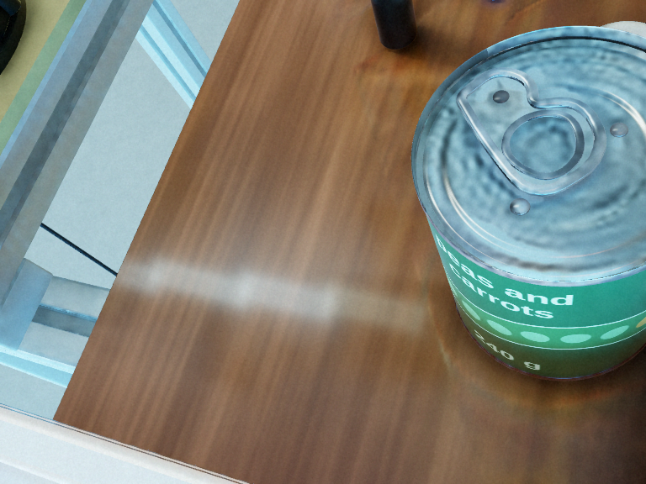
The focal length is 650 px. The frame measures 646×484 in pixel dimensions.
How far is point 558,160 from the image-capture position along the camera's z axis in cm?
14.6

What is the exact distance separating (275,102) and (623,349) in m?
0.17

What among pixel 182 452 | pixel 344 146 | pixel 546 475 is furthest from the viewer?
pixel 344 146

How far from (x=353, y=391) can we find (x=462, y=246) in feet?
0.30

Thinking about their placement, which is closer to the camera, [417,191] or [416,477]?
[417,191]

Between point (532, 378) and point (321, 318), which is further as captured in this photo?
point (321, 318)

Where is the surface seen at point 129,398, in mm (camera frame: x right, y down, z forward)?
(-71, 58, 240)

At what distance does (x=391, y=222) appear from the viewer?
24.0 cm

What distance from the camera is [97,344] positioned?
25.5 centimetres

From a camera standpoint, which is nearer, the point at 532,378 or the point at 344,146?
the point at 532,378

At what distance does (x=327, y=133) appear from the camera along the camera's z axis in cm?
26.6

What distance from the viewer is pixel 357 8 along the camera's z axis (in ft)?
0.95

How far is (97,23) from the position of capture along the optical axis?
0.30m

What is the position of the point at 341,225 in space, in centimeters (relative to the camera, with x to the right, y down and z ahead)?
(0.7, -0.6, 24.5)

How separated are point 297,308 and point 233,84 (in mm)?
116

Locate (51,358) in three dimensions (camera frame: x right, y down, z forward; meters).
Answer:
(-0.118, 0.050, 0.282)

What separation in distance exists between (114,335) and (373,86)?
5.70 inches

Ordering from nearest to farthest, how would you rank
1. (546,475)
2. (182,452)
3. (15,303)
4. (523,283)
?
(523,283), (546,475), (182,452), (15,303)

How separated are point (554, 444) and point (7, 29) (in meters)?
0.25

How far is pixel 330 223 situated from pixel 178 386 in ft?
0.27

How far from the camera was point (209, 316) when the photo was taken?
245mm

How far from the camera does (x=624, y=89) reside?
148mm

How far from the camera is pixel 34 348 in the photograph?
0.29 meters
